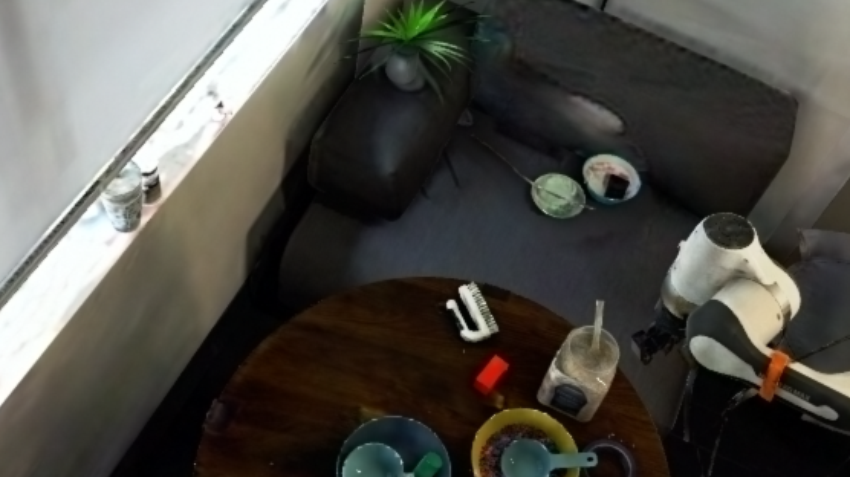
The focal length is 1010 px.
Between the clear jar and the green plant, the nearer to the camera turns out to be the clear jar.
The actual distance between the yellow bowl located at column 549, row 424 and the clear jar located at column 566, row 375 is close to 0.09 meters.
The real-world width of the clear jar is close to 0.10 meters.
